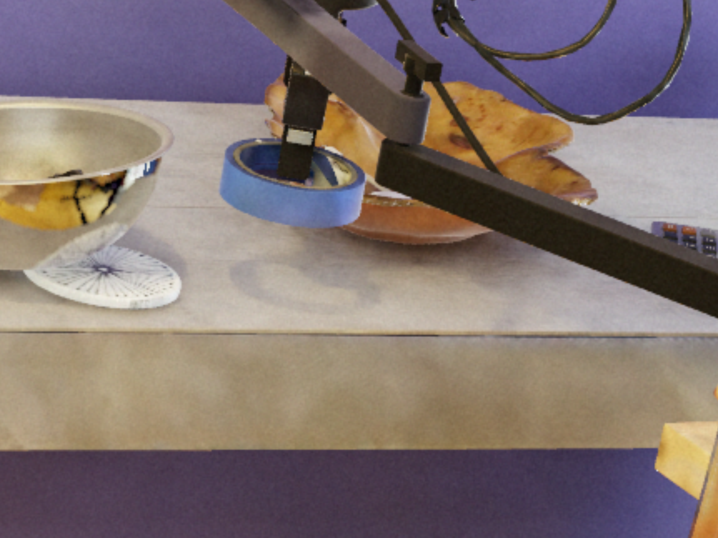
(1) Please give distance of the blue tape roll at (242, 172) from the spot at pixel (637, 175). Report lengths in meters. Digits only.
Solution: 0.54
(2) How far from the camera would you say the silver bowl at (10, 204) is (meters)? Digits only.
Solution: 2.93
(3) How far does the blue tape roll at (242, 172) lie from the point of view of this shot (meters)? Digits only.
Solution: 3.01
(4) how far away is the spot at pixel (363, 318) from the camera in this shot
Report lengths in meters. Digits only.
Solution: 3.06
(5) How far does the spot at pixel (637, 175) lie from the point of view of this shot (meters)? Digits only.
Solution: 3.47
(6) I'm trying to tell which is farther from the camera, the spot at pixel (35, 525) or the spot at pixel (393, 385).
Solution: spot at pixel (35, 525)
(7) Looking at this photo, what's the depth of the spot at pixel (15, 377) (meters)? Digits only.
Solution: 2.94
